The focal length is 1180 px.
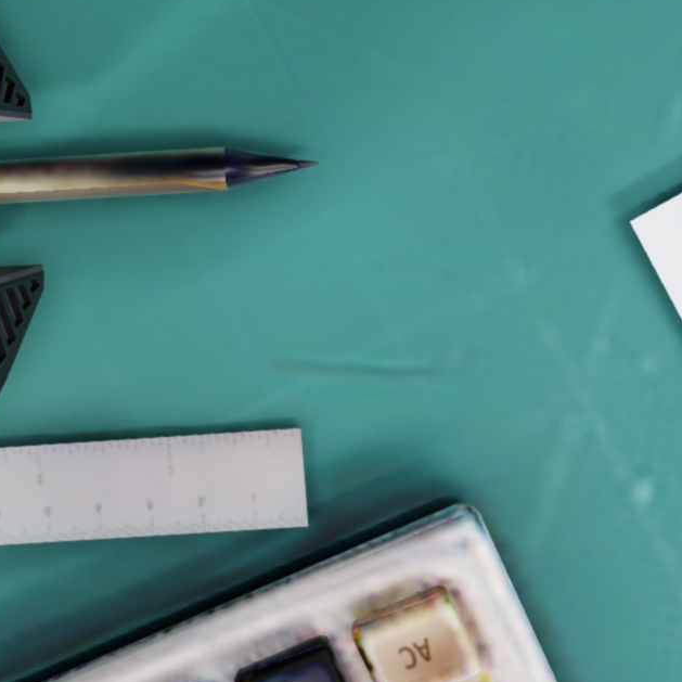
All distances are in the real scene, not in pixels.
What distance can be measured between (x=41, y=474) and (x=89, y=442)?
1.1cm

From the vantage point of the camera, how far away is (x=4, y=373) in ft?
0.626

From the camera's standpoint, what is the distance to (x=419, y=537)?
0.218 m

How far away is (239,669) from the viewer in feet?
0.720

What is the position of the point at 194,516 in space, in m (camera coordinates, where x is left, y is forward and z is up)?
(0.028, 0.226, -0.034)

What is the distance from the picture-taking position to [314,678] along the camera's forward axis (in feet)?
0.705

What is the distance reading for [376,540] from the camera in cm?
22.4

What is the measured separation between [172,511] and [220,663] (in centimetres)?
2.9

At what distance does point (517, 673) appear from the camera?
21.9 centimetres

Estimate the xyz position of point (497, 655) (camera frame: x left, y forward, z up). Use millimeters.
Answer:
(-28, 218, -57)

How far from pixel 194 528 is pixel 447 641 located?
5.1cm

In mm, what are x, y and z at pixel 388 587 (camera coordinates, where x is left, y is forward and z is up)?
(-9, 218, -45)

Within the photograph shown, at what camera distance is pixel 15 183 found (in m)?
0.210

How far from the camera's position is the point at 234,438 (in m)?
0.224

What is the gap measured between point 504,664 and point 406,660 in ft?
0.061

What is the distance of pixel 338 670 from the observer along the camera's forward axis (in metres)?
0.216
